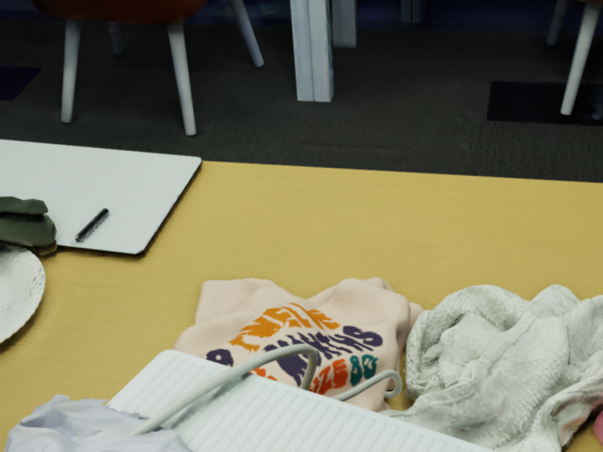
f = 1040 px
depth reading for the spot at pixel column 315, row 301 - 1.004 meters
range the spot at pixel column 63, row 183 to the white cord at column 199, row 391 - 0.752 meters
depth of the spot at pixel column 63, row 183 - 1.226 meters
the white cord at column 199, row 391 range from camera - 0.523 meters
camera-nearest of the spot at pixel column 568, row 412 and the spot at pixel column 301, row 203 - The spot at pixel column 568, row 412
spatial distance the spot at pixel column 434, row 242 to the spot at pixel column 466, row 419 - 0.293 meters
